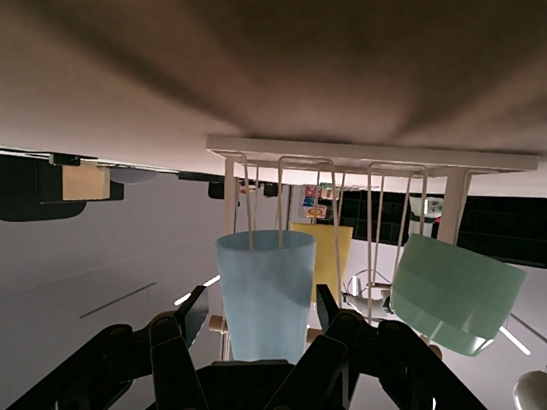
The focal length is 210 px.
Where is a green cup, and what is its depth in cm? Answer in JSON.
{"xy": [443, 294], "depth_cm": 13.1}
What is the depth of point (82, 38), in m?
0.053
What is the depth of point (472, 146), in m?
0.125
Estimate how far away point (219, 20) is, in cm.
4.3
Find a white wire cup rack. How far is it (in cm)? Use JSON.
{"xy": [450, 223], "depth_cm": 19.7}
